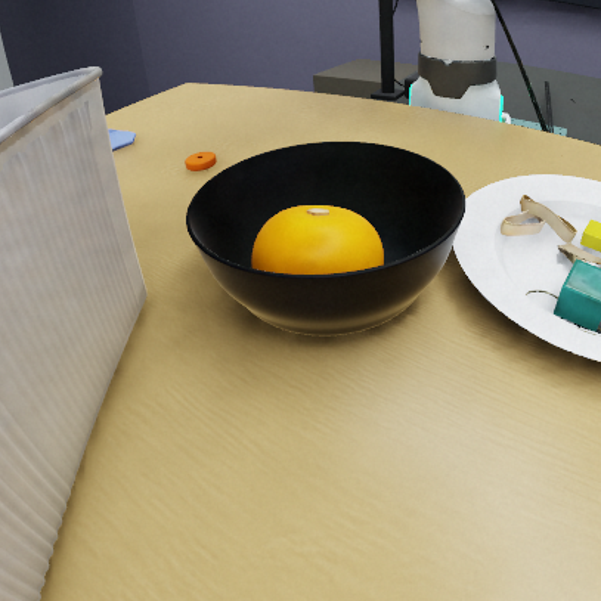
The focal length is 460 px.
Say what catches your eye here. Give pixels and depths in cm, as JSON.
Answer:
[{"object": "rubber band", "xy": [513, 226], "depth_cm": 31.5}, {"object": "black bowl", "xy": [378, 189], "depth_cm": 34.0}]

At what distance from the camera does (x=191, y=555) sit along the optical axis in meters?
0.180

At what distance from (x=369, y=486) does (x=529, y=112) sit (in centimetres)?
96.3

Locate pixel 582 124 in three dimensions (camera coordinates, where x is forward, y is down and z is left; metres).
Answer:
(0.810, -0.370, -0.607)

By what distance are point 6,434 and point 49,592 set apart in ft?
0.266

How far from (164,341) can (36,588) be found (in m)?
0.170

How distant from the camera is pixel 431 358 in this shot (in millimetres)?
255

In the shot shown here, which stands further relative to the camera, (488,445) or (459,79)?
(459,79)

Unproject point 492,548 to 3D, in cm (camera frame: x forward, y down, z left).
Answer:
(16.7, 10.8, -8.0)

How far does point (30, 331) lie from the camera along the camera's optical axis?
17.7 centimetres

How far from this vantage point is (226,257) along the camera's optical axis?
0.308 m

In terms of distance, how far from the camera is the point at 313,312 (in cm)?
23.2

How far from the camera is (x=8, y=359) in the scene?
161 millimetres

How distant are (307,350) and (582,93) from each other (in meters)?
1.191

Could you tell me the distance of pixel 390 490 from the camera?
0.197 meters

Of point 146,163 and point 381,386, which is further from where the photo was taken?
point 146,163

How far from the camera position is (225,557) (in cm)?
17.9

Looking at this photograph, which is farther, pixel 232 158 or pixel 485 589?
pixel 232 158
